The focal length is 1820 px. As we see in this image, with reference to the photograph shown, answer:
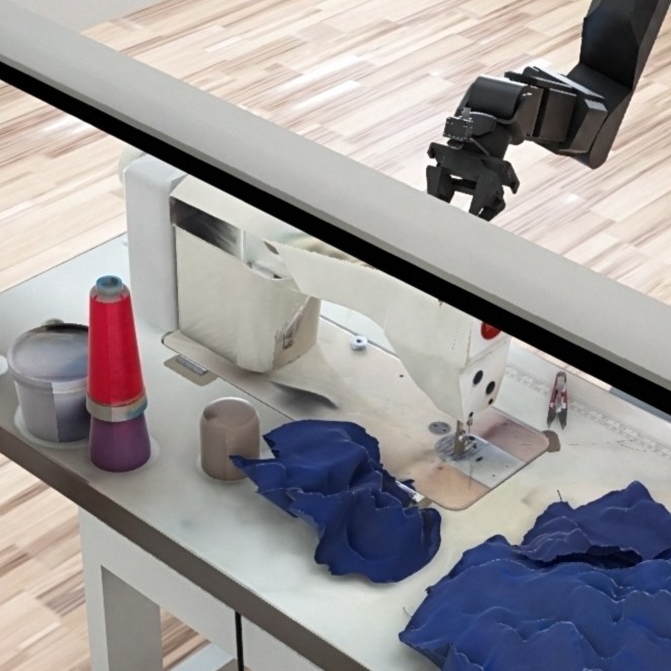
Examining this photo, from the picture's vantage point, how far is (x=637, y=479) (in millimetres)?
2004

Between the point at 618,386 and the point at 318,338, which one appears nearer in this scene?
the point at 618,386

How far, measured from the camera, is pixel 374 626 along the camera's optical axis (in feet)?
5.92

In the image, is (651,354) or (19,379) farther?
(19,379)

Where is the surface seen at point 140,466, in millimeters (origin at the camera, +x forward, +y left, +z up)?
(2011, 215, -144)

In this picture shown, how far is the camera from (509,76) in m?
2.17

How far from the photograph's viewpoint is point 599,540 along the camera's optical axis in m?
1.89

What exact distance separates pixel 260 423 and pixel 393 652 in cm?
39.6

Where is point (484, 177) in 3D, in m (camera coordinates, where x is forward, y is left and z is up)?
(2.071, -0.170, 0.181)

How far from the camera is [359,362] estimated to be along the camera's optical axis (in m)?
2.19

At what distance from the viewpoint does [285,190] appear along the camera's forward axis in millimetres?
1476

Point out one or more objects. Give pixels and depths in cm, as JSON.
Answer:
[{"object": "beige-brown thread spool", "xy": [238, 418], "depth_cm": 196.2}, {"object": "red purple thread cone", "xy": [126, 444], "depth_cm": 198.7}]

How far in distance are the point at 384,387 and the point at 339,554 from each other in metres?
0.33

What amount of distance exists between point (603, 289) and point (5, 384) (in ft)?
3.21

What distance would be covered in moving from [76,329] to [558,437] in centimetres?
56.3

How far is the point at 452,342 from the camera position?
1911mm

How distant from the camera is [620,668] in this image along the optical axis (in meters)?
1.67

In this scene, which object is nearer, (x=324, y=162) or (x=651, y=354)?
(x=651, y=354)
